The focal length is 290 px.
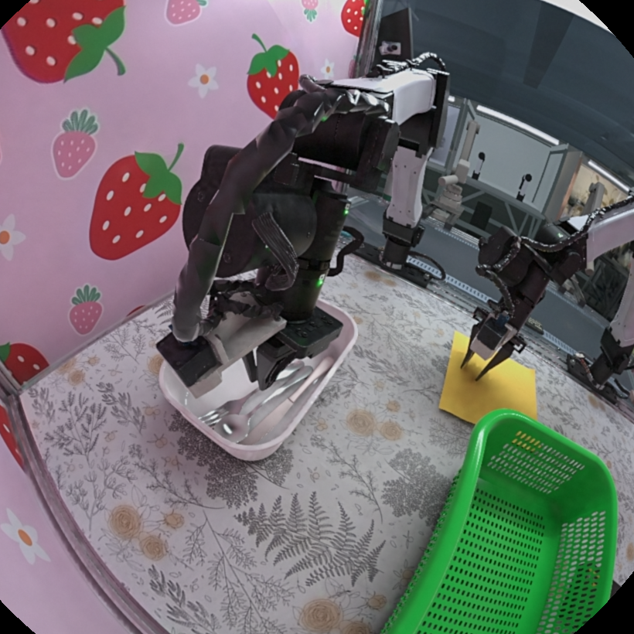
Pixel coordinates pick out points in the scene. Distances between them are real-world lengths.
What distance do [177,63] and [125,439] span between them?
0.534 m

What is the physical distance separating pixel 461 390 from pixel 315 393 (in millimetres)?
260

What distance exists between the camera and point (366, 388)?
0.389 meters

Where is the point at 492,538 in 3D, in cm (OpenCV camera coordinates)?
(21.4, 26.5, 22.8)

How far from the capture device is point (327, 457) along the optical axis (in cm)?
30.4

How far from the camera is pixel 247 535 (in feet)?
0.726

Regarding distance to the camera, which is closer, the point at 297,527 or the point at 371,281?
the point at 297,527

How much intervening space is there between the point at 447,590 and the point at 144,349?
1.641 ft

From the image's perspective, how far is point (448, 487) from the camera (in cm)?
28.6

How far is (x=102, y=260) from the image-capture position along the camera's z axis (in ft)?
1.200

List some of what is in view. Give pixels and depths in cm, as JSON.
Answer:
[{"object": "silver spoon", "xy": [230, 426], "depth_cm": 30.7}, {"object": "green plastic basket", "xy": [479, 454], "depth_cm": 22.0}, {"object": "silver knife", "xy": [272, 417], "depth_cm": 32.5}]

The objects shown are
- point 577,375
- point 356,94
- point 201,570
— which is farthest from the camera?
point 577,375

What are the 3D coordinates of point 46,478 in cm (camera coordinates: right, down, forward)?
(-33.6, 20.5, 20.3)

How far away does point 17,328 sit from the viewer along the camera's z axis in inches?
10.37

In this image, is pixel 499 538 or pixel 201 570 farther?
pixel 499 538

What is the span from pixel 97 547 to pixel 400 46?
3.855 feet

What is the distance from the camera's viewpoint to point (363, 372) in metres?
0.411

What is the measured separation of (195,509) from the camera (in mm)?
230
